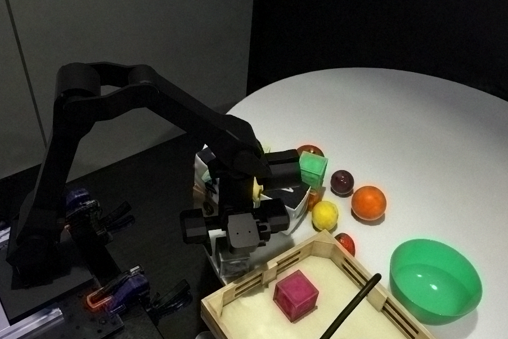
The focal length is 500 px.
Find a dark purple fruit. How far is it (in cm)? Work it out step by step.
Location: (341, 182)
Edge pixels: (330, 182), (354, 182)
Span in the image = 354 − 330 = 24 px
Real span ≈ 5.1 cm
Distance = focal length × real span ÷ span in the image = 500 × 5.1 ÷ 24 = 106.2 cm
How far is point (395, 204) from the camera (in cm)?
108.3
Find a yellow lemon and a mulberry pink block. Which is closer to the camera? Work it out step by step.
Yellow lemon: pixel (320, 216), depth ≈ 99.1 cm
Mulberry pink block: pixel (295, 298), depth ≈ 83.6 cm
Compare the depths: 83.6 < 99.1
Closer to the camera: mulberry pink block
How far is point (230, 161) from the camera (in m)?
0.736
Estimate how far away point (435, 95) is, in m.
1.400
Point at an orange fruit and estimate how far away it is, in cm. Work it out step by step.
Location: (375, 206)
Edge pixels: (351, 203), (386, 203)
Span in the image = 386 − 351 = 35 px
Real span ≈ 7.0 cm
Distance = focal length × real span ÷ span in the image = 500 × 7.0 ÷ 35 = 100.0 cm
